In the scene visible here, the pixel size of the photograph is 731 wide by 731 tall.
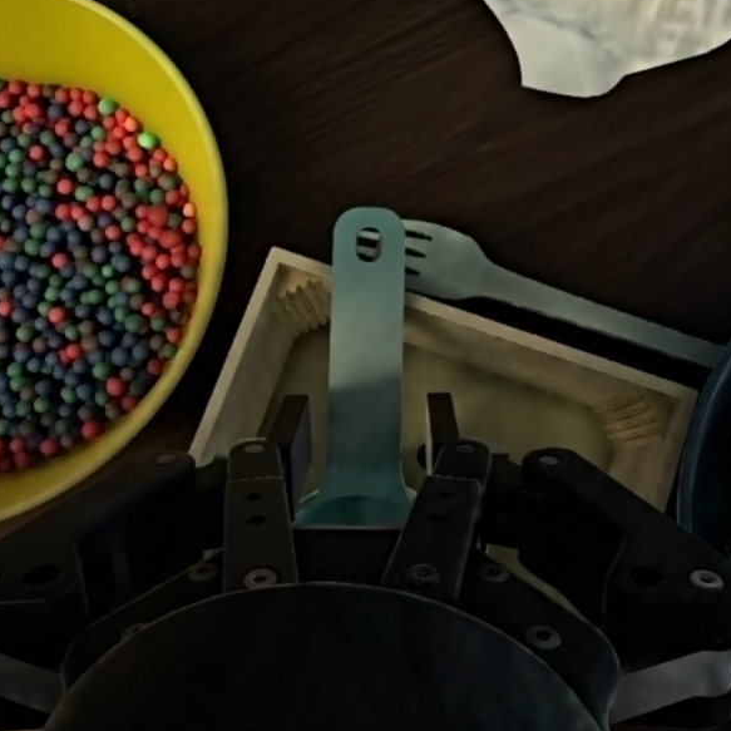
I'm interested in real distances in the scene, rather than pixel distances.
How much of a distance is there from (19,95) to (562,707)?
28.0cm

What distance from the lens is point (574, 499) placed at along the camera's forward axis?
147mm

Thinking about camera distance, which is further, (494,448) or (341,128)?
(341,128)

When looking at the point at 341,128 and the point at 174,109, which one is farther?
the point at 341,128

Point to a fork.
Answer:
(469, 268)

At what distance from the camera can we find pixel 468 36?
0.293 metres

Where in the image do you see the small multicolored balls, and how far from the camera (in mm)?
[59, 300], 256 mm

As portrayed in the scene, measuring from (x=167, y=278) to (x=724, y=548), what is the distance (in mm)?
216

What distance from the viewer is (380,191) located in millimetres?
285

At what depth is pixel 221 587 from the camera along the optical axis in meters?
0.123

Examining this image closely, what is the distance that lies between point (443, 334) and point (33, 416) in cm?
13.8

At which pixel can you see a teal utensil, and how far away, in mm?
(369, 428), 213 mm

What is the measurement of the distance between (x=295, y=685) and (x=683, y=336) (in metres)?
0.236

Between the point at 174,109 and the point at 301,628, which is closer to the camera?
the point at 301,628

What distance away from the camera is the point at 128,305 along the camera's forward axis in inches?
9.79

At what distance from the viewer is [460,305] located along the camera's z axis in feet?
0.902

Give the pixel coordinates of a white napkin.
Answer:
(561,3)

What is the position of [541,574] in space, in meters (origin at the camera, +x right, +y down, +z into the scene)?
(0.039, 0.047, 0.161)

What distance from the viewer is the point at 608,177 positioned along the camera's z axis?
0.918 ft

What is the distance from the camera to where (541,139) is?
0.284 meters

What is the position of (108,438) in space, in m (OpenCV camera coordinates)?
(-0.078, 0.022, 0.225)
